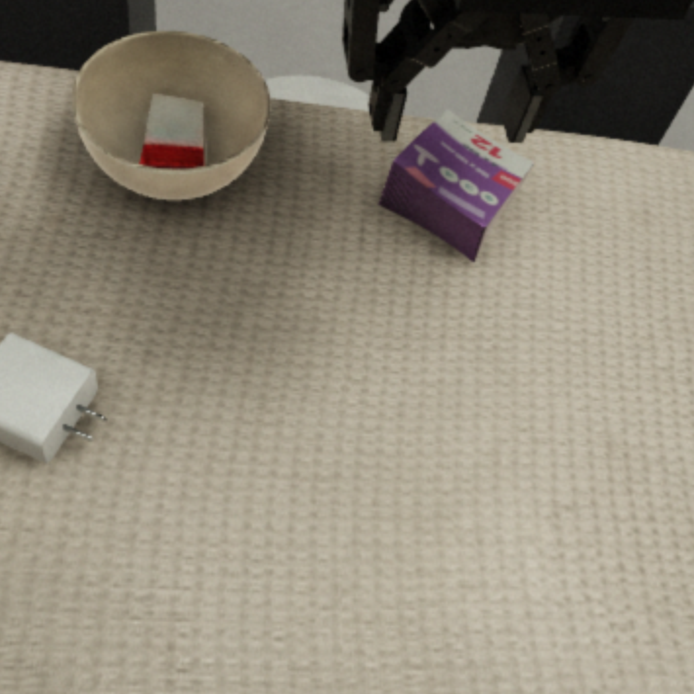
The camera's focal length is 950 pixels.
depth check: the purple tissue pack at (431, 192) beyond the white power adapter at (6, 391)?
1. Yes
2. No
1
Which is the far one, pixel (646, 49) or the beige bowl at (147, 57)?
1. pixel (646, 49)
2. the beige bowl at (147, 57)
1
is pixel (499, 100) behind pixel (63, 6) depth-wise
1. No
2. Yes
2
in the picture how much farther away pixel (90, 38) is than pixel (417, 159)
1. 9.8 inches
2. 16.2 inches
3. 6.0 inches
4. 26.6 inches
1
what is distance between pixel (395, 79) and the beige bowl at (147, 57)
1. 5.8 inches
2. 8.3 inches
2
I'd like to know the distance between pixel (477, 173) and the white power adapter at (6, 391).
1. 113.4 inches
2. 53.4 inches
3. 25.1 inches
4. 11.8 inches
4
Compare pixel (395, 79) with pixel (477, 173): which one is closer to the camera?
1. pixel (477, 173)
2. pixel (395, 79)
2
